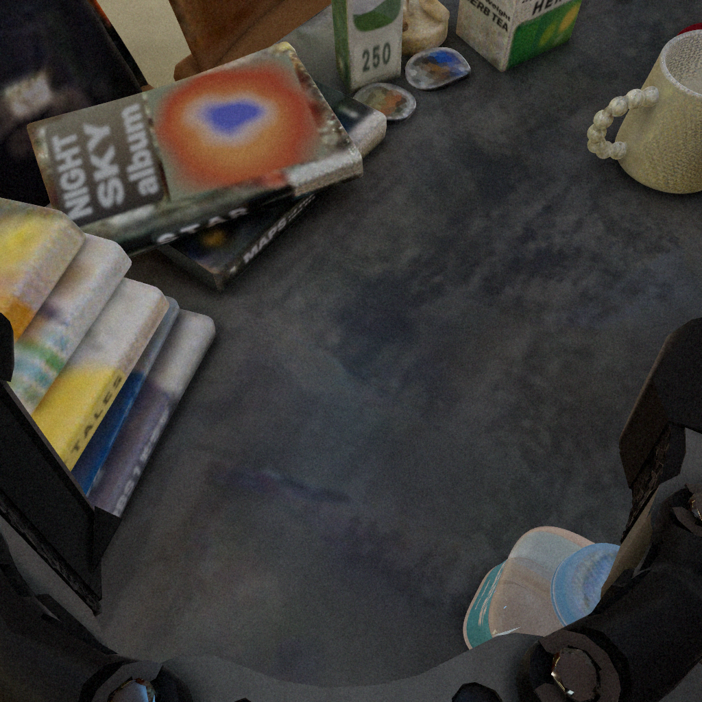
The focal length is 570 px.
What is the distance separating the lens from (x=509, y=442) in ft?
1.25

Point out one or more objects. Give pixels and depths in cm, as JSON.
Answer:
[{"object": "pale yellow book", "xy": [110, 362], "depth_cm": 34.4}, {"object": "night sky album book", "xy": [235, 154], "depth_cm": 45.5}, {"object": "small oval disc", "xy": [432, 69], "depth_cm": 55.7}]

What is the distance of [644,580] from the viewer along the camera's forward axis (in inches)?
2.59

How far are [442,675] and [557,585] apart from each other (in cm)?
14.8

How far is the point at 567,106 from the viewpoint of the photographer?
528 mm

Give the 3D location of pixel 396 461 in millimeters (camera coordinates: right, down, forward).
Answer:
(30, 73, 381)

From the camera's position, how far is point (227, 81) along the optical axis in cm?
49.3

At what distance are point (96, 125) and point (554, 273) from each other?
38.9 centimetres

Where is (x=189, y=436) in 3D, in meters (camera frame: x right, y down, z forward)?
(-0.112, 0.059, 0.397)

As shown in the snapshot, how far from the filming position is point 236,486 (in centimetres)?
37.8

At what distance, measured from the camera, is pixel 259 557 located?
1.171 feet

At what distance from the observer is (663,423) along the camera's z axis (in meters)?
0.10

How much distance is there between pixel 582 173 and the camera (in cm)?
48.9

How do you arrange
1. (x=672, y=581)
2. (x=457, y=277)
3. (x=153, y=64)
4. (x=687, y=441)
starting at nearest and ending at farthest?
(x=672, y=581)
(x=687, y=441)
(x=457, y=277)
(x=153, y=64)

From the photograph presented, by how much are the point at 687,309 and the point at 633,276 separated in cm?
4.5

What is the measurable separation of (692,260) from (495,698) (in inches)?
18.32

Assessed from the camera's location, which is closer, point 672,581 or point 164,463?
point 672,581

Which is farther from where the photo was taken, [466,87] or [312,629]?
[466,87]
